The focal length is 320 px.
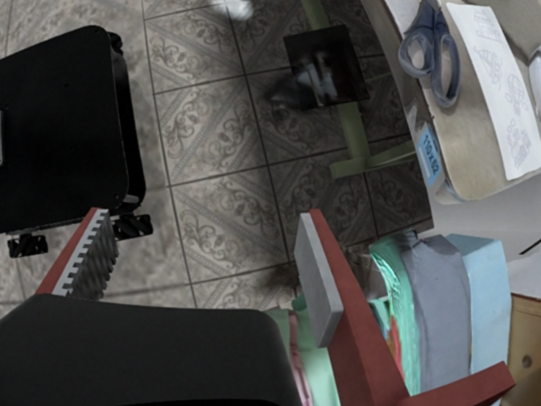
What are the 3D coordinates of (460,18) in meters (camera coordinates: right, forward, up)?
(0.238, 0.288, 0.207)

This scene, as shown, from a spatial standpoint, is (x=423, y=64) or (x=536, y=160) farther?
(x=536, y=160)

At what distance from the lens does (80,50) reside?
0.696 meters

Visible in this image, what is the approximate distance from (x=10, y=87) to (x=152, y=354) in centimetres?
104.6

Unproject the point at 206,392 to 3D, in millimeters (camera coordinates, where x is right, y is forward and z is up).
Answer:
(-3, 15, -10)

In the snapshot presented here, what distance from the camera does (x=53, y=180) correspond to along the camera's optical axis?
681 millimetres

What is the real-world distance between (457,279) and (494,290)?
9.4 centimetres

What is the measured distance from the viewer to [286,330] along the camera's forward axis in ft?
1.330

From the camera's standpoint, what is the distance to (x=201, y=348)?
1.9 cm

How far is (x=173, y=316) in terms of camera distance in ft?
0.075

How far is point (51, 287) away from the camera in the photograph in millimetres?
65

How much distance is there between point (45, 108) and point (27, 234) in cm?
46.3

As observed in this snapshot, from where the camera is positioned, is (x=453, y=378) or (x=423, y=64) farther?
(x=453, y=378)

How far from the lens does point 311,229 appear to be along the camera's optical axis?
0.319 feet

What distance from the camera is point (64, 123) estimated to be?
0.687 m

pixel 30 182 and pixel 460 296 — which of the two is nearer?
pixel 460 296

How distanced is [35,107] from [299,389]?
35.65 inches
